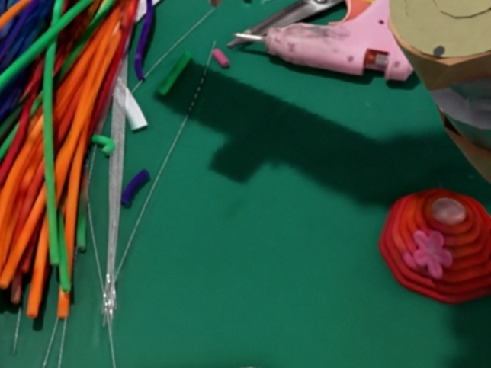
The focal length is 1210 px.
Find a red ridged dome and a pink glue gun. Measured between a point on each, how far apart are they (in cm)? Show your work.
Red ridged dome: at (447, 251), depth: about 74.5 cm
Pink glue gun: at (370, 49), depth: about 88.5 cm
Gap across the image: about 12.5 cm
Depth gap = 88.5 - 74.5 = 14.0 cm
Total distance = sqrt(gap across the image^2 + depth gap^2) = sqrt(12.5^2 + 14.0^2) = 18.8 cm
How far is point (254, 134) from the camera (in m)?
0.863
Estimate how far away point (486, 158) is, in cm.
41.4
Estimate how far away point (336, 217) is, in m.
0.808
